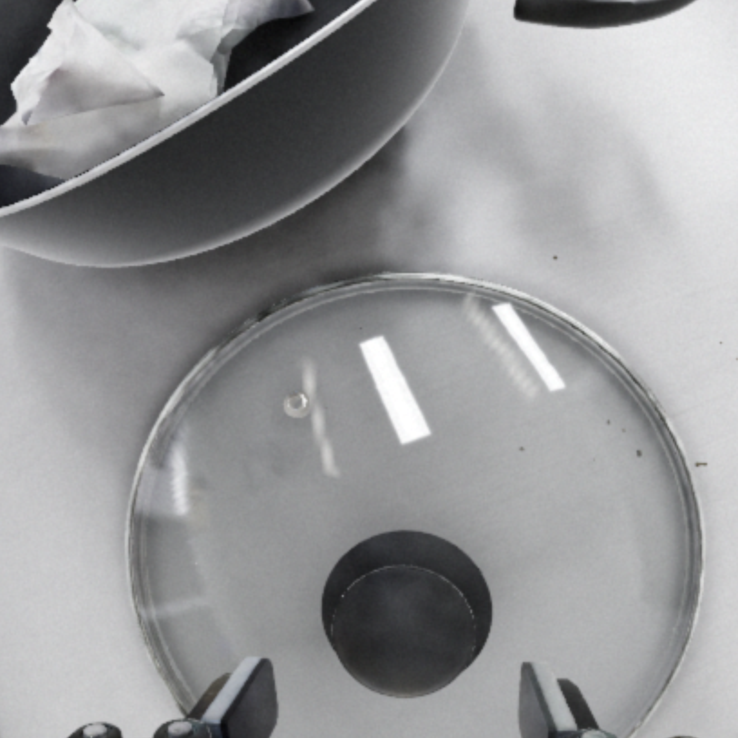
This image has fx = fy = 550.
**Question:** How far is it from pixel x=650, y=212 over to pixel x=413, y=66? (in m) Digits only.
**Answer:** 0.119

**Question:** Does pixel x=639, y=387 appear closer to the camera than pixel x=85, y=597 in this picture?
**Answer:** Yes

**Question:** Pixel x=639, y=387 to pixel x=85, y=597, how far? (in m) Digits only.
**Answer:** 0.266

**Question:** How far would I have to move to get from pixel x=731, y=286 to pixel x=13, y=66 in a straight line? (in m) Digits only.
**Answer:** 0.376

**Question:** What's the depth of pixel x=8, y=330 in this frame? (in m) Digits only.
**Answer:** 0.241

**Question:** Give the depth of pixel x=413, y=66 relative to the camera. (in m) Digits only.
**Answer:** 0.156

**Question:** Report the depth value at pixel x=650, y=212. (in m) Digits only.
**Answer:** 0.207

